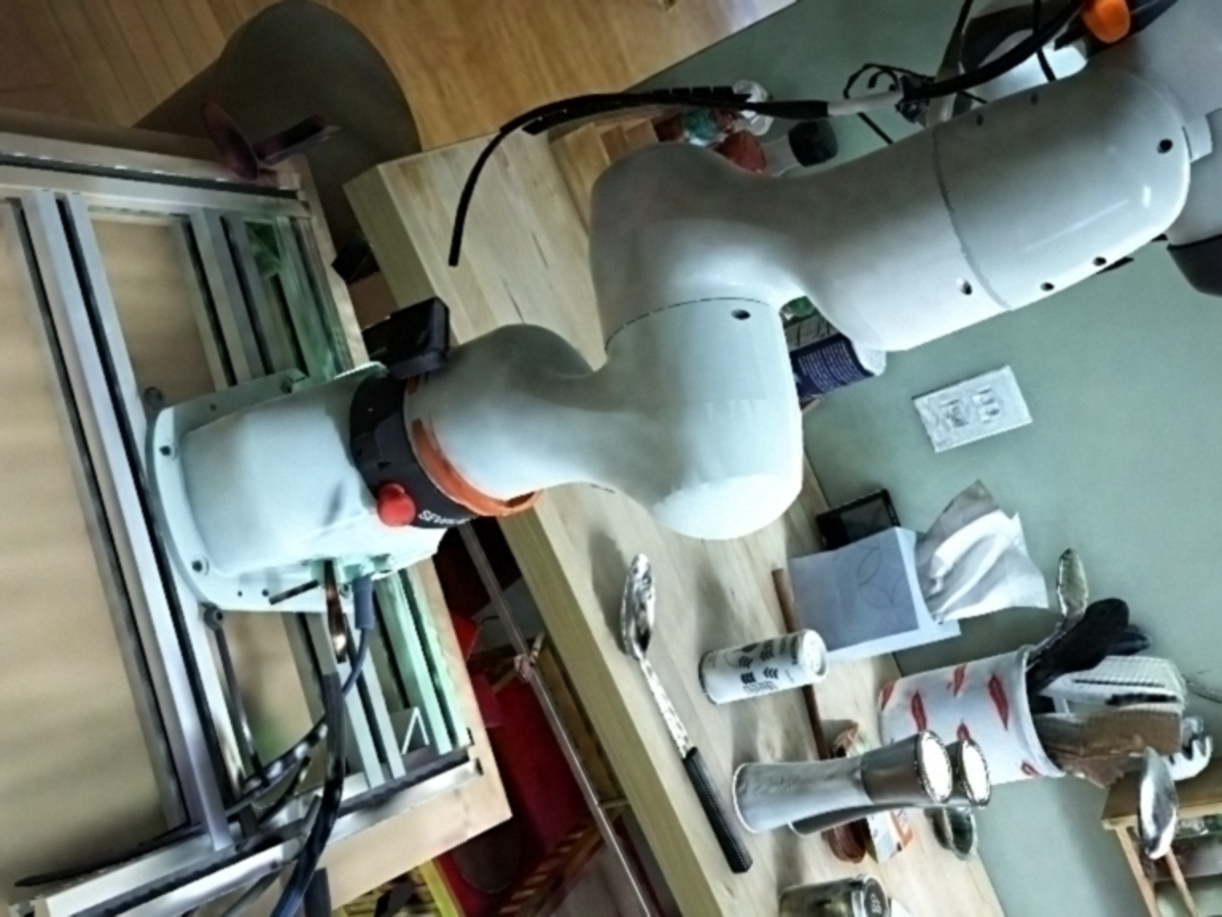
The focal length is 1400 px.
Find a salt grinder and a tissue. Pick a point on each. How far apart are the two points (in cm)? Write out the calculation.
Salt grinder: pixel (805, 790), depth ≈ 125.5 cm
Tissue: pixel (1004, 540), depth ≈ 143.4 cm
Offset across the image ≈ 31.3 cm
Depth offset = 143.4 − 125.5 = 17.9 cm
Distance = √(offset across the image² + depth offset²) = √(31.3² + 17.9²) = 36.1 cm
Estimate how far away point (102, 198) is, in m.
0.963
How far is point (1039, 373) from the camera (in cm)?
148.5
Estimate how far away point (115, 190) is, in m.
0.971
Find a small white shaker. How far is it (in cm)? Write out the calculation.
Position in the image: (762, 669)
Edge pixels: (746, 645), (758, 695)
Apparent span = √((758 − 746)² + (695 − 645)²) = 51 px
Actual span ≈ 4.7 cm
Distance from the camera = focal length × actual span ÷ apparent span = 1400 × 4.7 ÷ 51 = 129.0 cm
